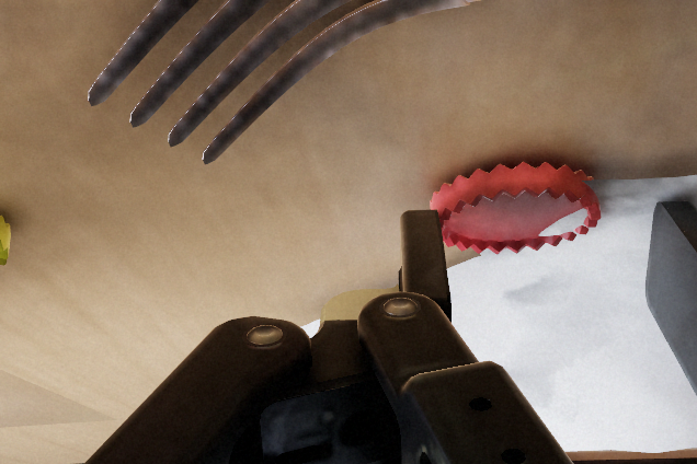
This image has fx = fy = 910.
Question: Quick one: depth of the spot at pixel (x=67, y=339)? Use centimeters.
Answer: Close to 25.9 centimeters.

Question: Vertically, in the gripper's view, how far is the spot at pixel (x=562, y=326) from the jaws' center line? Use centimeters.
Answer: Approximately 3.3 centimeters down.

Question: Before grasping the spot at pixel (x=77, y=439), what lateral and vertical alignment move is needed? Use centimeters.
Answer: 17.9 centimeters left and 19.5 centimeters down, then it's aligned.

Question: Tell me whether the jaws would still fall short of the spot at pixel (x=562, y=326) once pushed 1 centimeter along their axis.
Answer: yes

Question: How far must I push the gripper forward so the fingertips line up with the spot at pixel (x=77, y=439)? Use centimeters.
Answer: Something like 20.2 centimeters.

Question: Should the hand be moved left or right to match up with the spot at pixel (x=67, y=339)?
Answer: Left!

Question: How far do I need to slide sideways to line up with the spot at pixel (x=562, y=326)? Use centimeters.
Answer: It's 1.1 centimeters right.

